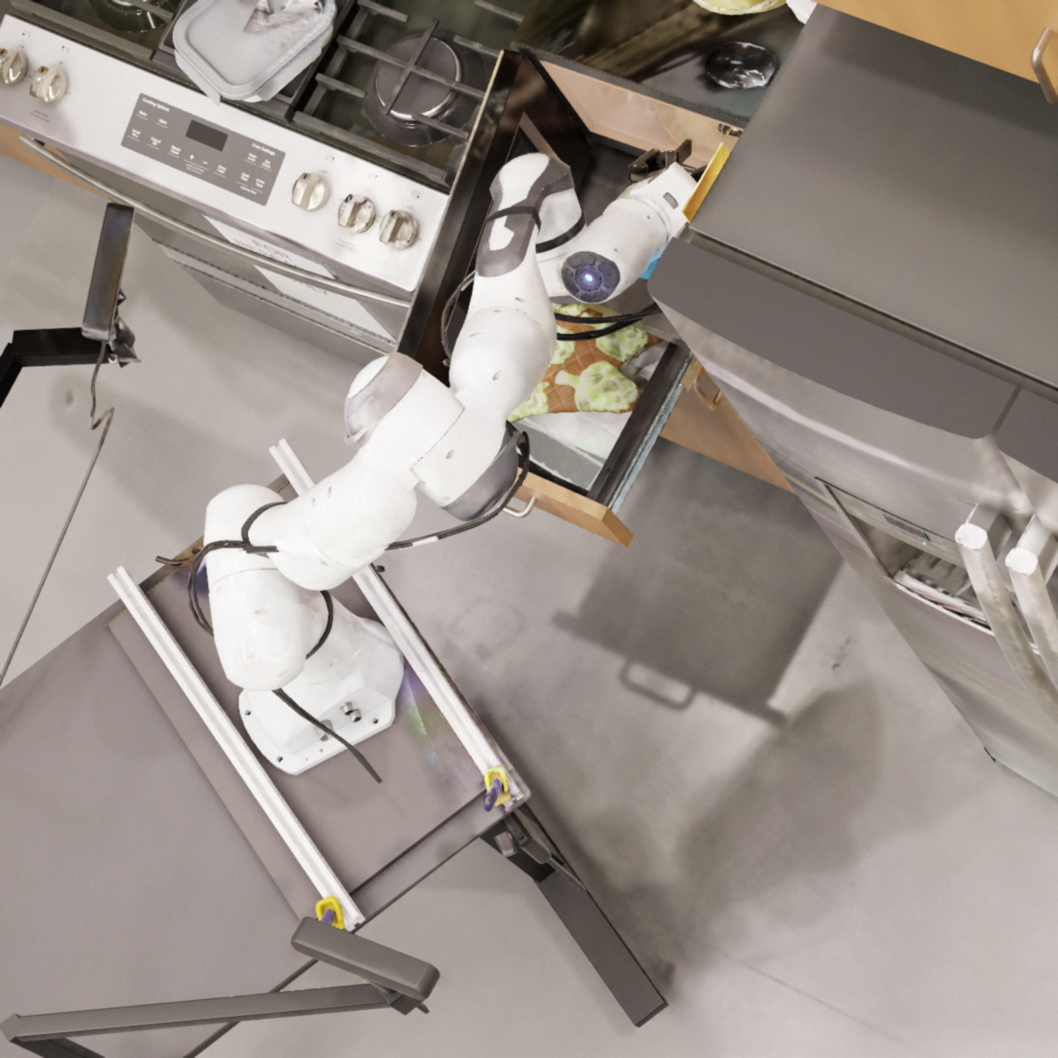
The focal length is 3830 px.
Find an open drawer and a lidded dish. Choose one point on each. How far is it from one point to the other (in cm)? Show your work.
Open drawer: pixel (611, 485), depth ≈ 497.8 cm
Lidded dish: pixel (237, 62), depth ≈ 507.7 cm
Difference in the image plane ≈ 74.7 cm
Depth difference = 507.7 − 497.8 = 9.9 cm
Total distance = √(difference in the image plane² + depth difference²) = √(74.7² + 9.9²) = 75.4 cm
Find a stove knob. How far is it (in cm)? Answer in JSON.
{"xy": [351, 215], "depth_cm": 502.3}
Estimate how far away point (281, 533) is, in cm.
443.9
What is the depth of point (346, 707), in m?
4.781
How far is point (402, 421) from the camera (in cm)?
434.5
